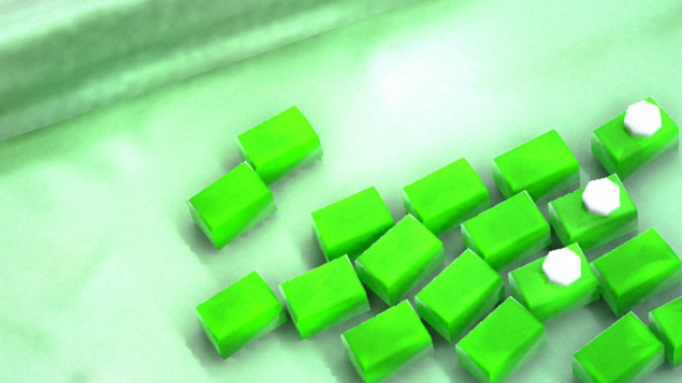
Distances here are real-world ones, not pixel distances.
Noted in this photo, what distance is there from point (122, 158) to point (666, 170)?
107 mm

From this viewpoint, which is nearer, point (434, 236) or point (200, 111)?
point (434, 236)

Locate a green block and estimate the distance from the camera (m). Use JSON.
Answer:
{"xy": [504, 225], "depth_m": 0.400}

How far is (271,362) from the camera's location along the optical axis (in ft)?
1.319

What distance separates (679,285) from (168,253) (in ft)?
0.320

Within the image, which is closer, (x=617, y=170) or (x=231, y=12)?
(x=617, y=170)

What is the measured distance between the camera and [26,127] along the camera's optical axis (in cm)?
43.5

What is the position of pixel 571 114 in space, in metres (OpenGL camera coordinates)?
(0.045, 0.015, -0.420)

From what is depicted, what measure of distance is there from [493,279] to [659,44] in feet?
0.213

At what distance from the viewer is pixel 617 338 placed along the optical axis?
15.16 inches

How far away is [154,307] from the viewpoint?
41.1cm

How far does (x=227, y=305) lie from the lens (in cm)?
39.9

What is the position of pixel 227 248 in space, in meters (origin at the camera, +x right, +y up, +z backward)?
(-0.022, -0.011, -0.416)

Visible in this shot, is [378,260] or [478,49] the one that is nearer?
[378,260]

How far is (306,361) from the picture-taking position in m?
0.401

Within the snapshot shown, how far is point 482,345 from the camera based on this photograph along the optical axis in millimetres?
388

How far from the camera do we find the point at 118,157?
16.91 inches

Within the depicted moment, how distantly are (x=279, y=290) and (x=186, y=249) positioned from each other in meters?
0.024
